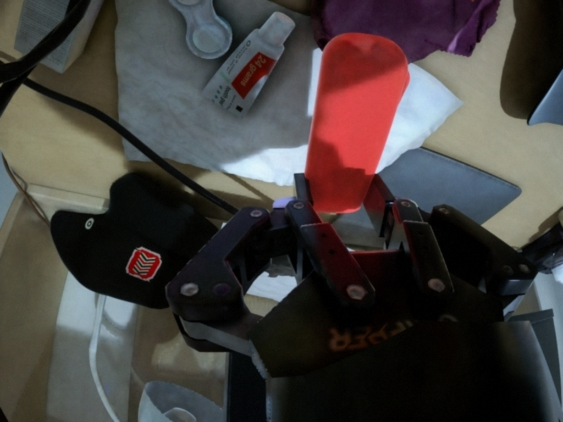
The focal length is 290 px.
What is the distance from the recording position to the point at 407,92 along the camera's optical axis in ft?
0.667

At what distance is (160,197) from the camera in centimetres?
28.9

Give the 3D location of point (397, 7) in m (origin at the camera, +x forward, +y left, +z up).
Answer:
(0.136, -0.072, 0.126)

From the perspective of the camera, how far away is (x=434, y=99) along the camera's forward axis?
0.655ft

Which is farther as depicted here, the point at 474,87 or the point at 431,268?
the point at 474,87

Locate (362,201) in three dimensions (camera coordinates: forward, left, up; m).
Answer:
(0.170, -0.049, 0.006)

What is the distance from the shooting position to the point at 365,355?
0.044 meters

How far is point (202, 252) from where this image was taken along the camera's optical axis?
0.096m

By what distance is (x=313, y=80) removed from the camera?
7.95 inches

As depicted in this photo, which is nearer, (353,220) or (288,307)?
(288,307)

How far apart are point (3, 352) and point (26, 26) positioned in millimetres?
393

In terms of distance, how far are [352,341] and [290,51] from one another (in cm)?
18.6

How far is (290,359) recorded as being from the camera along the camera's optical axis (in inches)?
2.50

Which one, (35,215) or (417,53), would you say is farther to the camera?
(35,215)

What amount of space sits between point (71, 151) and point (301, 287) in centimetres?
30.7

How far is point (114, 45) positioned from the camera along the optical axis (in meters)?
0.165

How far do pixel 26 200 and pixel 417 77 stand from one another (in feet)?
1.588
